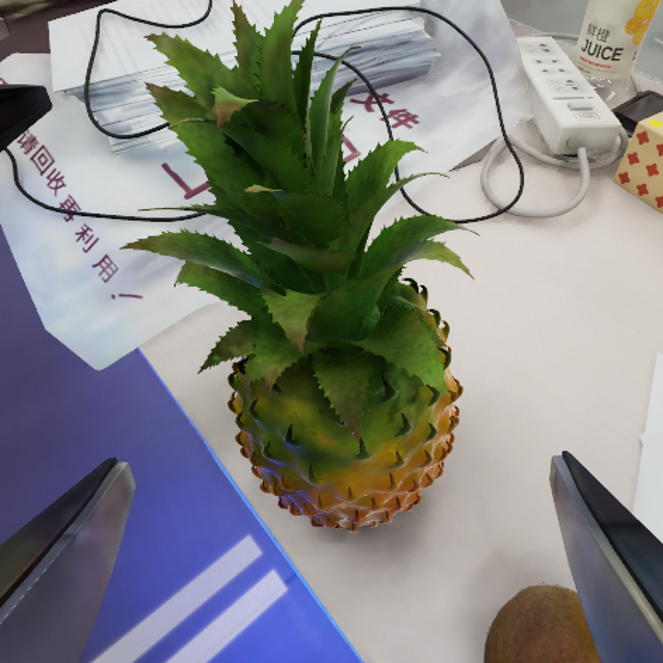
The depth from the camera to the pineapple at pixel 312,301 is twelve centimetres.
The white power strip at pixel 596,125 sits thirty-nine centimetres from the camera.
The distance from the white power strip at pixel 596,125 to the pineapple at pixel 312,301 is thirty-nine centimetres.
